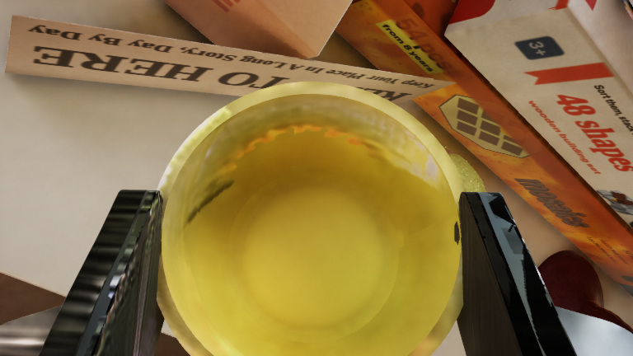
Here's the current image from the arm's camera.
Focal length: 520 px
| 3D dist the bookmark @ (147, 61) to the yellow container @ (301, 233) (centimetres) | 8.1 |
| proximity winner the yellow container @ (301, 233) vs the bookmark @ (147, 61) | yellow container |
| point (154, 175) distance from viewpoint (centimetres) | 19.6 |
